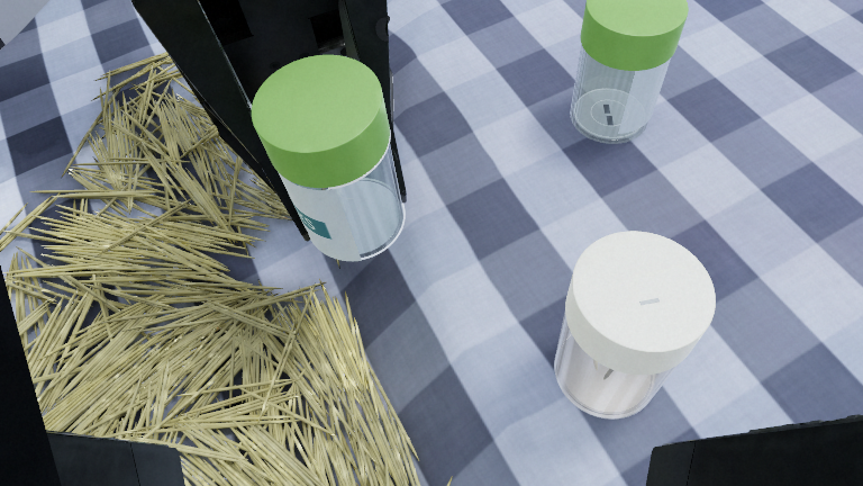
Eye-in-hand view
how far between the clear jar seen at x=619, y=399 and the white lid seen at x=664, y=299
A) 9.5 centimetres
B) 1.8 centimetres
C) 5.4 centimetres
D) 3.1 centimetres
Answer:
C
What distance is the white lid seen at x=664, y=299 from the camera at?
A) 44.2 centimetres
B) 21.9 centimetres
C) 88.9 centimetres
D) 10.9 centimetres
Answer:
B
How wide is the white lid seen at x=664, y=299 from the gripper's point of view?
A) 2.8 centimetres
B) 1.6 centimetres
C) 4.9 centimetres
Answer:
C
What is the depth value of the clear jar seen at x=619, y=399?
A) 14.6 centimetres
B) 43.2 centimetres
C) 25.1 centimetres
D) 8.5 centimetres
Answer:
C
